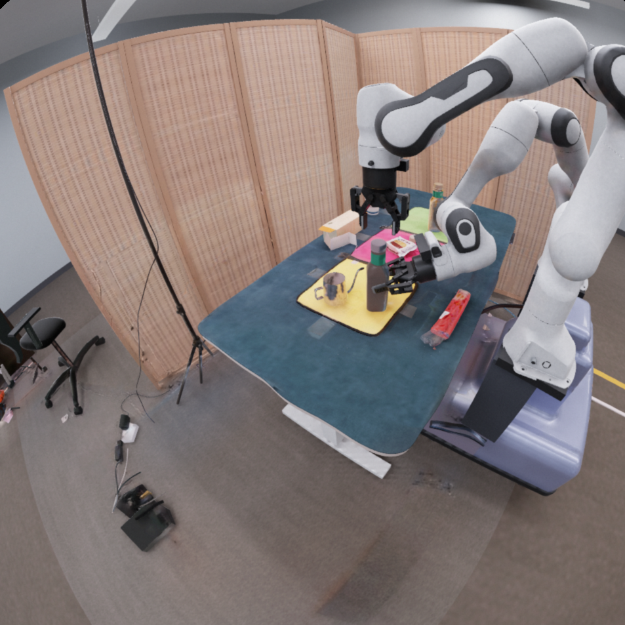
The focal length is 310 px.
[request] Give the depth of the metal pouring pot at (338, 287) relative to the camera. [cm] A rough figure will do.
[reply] 84 centimetres
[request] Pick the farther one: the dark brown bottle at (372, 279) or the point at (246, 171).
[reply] The point at (246, 171)
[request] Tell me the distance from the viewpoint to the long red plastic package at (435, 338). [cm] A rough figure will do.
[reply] 73 centimetres
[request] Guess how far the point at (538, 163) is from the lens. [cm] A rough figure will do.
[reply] 122 centimetres
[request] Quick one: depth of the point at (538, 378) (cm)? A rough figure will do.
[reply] 58 centimetres
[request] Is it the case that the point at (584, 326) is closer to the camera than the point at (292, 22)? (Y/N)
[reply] Y
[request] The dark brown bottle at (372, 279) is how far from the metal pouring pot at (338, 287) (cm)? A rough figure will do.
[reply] 11 centimetres
